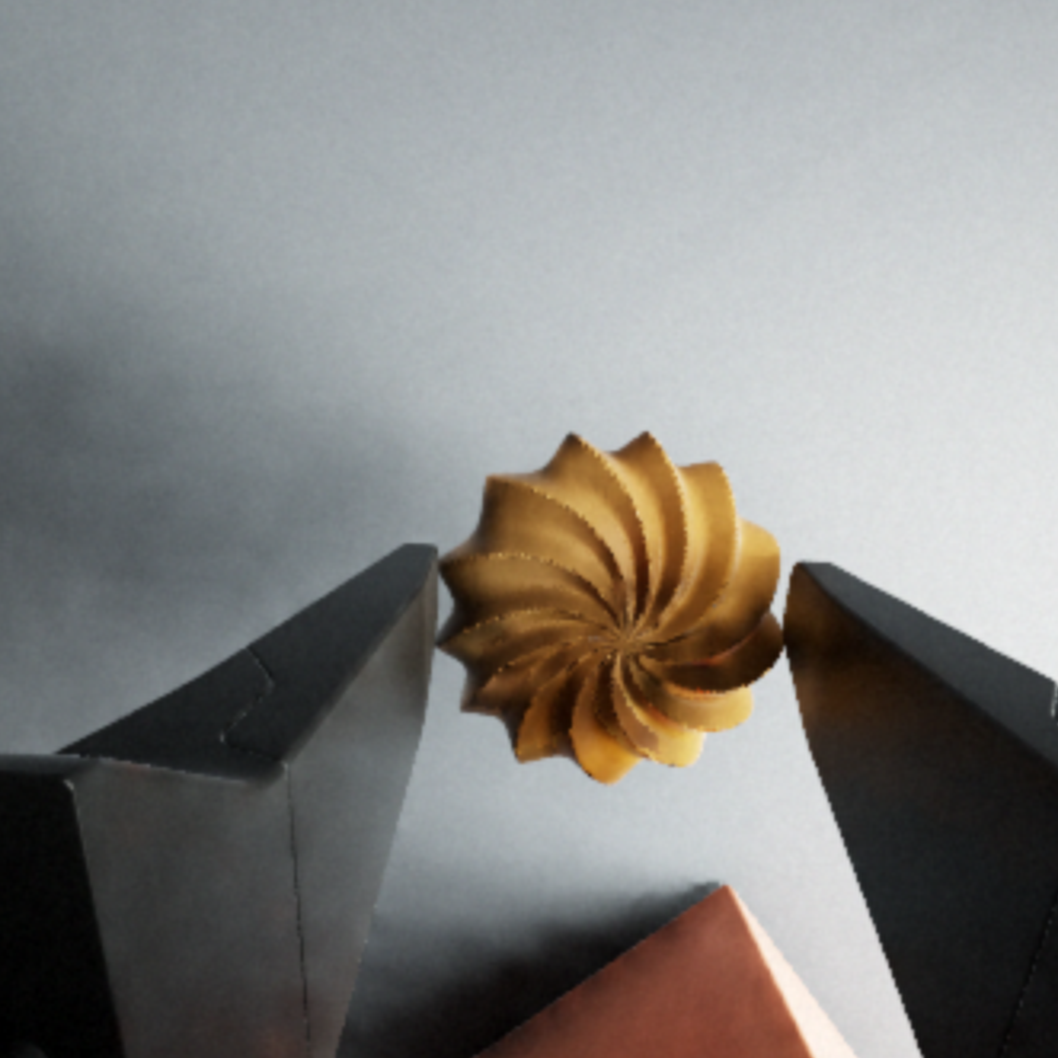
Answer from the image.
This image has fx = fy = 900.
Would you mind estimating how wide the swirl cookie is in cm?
3.8 cm.
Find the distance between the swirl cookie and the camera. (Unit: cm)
10.2 cm.
